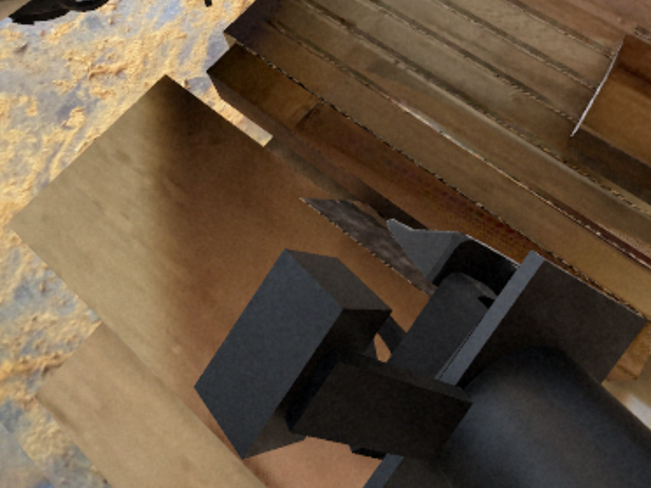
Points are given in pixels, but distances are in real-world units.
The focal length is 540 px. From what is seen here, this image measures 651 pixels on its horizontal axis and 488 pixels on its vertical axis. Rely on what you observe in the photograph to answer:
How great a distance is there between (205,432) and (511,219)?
22.6cm

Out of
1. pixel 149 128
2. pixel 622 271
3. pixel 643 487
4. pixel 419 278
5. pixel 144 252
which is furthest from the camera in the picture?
pixel 149 128

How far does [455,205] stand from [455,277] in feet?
0.501

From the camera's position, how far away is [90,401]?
0.366 metres

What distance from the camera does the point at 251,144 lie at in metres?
0.359

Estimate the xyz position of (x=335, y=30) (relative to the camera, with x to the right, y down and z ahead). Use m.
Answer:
(0.007, -0.158, 0.375)

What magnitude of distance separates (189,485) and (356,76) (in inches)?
10.84

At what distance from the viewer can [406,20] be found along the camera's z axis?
1.226ft

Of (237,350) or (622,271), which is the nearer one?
(237,350)

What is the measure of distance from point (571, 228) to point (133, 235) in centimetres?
27.2

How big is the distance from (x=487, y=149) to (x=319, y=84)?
12.3 centimetres

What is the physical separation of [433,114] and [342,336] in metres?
0.256

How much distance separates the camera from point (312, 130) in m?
0.352

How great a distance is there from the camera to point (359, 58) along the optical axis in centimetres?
36.7

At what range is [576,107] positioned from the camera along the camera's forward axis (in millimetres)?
343

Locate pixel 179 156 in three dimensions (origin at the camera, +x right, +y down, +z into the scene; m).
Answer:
(-0.098, -0.061, 0.362)

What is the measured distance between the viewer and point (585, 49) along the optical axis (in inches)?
13.89

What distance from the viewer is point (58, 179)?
1.199 ft

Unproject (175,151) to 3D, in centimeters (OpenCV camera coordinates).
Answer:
(-10.1, -6.5, 36.3)

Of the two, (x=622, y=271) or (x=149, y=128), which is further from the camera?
(x=149, y=128)

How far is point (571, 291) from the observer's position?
17.0cm

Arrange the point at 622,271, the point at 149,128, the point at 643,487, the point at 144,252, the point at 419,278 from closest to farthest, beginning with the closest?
the point at 643,487 < the point at 419,278 < the point at 622,271 < the point at 144,252 < the point at 149,128

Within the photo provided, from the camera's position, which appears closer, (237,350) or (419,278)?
(237,350)
